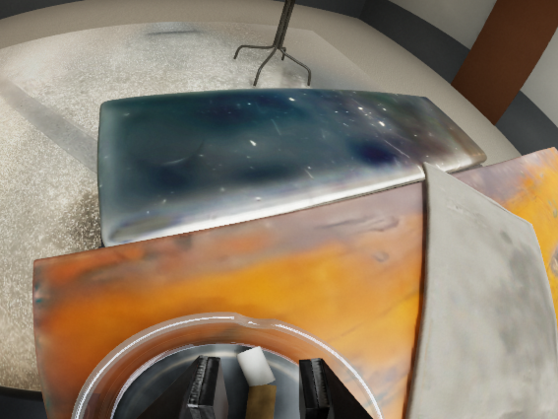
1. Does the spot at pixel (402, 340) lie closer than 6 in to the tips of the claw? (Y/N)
Y
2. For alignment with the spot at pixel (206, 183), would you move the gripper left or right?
left
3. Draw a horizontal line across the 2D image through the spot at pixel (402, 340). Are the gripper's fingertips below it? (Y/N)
Y
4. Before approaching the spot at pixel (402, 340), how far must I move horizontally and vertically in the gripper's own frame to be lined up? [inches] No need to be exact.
3 right / 1 down
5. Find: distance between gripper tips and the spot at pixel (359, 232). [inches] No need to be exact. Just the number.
5
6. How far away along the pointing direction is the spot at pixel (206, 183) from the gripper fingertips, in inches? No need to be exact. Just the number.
16
